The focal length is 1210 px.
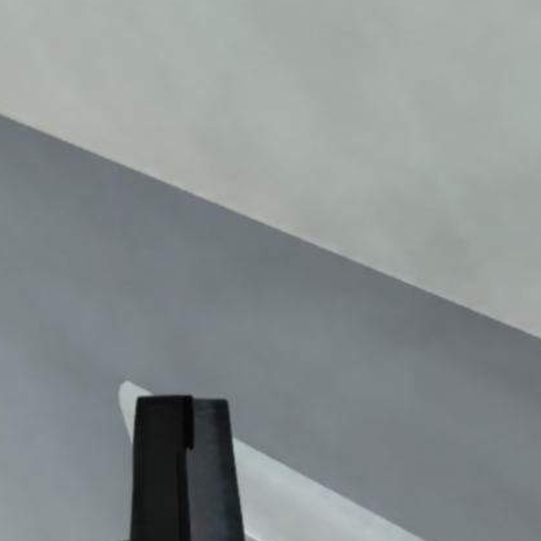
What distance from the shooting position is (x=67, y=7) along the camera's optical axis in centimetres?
14.6

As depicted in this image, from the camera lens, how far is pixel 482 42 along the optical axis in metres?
0.106

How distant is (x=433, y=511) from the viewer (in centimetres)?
21.6

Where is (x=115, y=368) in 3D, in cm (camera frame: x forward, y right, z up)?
(27.0, -3.5, -2.2)

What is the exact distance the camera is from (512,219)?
11.5cm

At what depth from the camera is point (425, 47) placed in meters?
0.111

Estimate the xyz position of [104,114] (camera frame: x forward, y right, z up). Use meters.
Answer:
(0.154, -0.021, 0.020)

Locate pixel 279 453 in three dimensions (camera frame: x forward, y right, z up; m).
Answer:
(0.241, 0.002, -0.037)

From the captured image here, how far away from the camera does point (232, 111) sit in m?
0.135

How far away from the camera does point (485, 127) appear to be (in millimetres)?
111

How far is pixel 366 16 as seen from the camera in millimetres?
113

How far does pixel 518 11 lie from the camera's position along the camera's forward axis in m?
0.102
